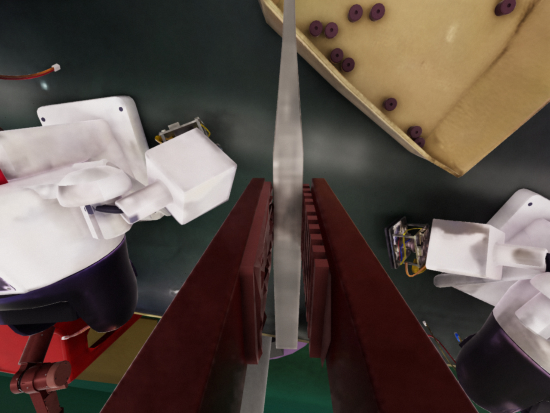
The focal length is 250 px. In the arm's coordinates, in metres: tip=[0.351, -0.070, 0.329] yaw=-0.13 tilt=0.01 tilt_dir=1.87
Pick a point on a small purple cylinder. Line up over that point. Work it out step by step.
Small purple cylinder: at (506, 4)
Where the gripper would land: (288, 130)
Offset right in the picture ≈ 0.197 m
Offset up in the picture ≈ 0.112 m
Picture right, in the arm's axes = (cos(yaw), sin(yaw)) = (cos(-0.13), sin(-0.13)) = (0.992, -0.130)
Picture up, in the arm's axes = (-sin(yaw), cos(yaw)) = (0.130, 0.992)
Move = offset right * picture right + offset up * picture up = 0.197 * (0.992, -0.130) + 0.112 * (0.130, 0.992) = (0.210, 0.085) m
New position = tip + move = (0.351, -0.070) + (0.210, 0.085) = (0.561, 0.015) m
Length of the move = sqrt(0.210^2 + 0.085^2) = 0.227 m
Lined up to begin with (within 0.02 m)? 0.227 >= 0.02, so no
